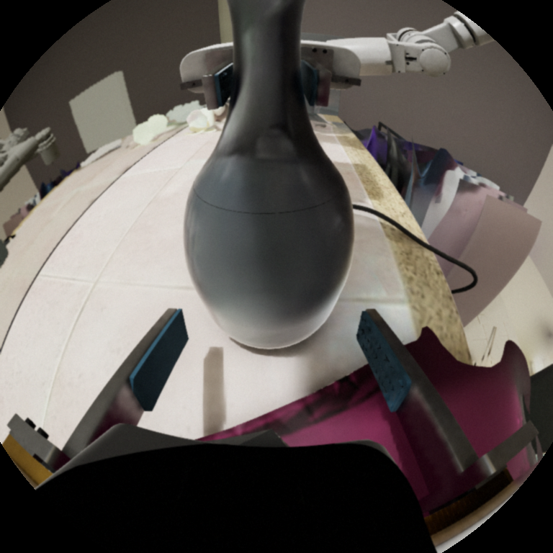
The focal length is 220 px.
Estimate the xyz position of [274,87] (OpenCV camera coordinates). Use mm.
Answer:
(-1, -82, 72)

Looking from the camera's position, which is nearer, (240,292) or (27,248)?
(240,292)

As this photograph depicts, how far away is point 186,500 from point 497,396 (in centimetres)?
17.4

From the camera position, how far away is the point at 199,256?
0.353 ft

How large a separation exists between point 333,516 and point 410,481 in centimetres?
11.0

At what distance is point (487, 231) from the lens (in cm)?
44.9

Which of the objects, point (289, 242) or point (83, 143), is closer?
point (289, 242)

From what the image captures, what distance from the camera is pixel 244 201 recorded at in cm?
9.3

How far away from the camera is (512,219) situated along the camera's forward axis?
41.1 cm

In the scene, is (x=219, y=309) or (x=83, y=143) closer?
(x=219, y=309)

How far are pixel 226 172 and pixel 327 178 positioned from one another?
5.0 centimetres

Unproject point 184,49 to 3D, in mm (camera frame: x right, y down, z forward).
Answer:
(-311, -770, 419)

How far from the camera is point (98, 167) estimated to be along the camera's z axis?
0.957 ft

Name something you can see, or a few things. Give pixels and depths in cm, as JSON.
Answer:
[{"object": "black cord", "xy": [390, 222], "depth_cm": 22.5}]

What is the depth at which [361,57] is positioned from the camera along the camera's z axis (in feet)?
0.641

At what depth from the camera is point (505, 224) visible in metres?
0.422

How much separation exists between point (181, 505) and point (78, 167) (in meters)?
0.460

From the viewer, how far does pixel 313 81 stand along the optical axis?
7.3 cm
